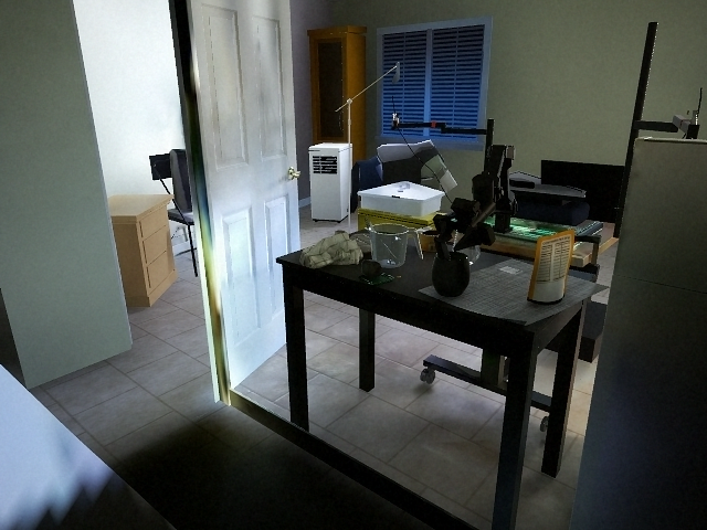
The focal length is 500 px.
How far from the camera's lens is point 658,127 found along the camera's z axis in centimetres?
161.4

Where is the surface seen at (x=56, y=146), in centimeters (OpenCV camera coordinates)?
(-132.0, -52.8, 221.4)

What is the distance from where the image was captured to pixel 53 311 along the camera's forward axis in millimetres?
2345

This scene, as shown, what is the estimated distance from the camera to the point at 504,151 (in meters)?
1.53

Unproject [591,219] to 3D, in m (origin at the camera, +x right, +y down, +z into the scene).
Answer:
(1.054, -0.203, 2.203)

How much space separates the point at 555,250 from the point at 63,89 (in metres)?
2.14

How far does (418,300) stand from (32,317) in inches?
74.47

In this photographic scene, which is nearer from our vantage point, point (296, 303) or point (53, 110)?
point (296, 303)

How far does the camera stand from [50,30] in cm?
210.5

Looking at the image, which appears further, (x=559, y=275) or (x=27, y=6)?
(x=27, y=6)

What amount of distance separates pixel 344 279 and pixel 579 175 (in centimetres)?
125.0

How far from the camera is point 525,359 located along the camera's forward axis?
1211mm

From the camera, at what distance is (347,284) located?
5.055 feet

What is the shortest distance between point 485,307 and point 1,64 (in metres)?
2.10

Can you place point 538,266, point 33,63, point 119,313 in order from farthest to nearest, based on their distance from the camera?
point 119,313 → point 33,63 → point 538,266

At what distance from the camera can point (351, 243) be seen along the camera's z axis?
164.7 cm

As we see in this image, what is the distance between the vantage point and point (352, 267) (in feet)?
5.28
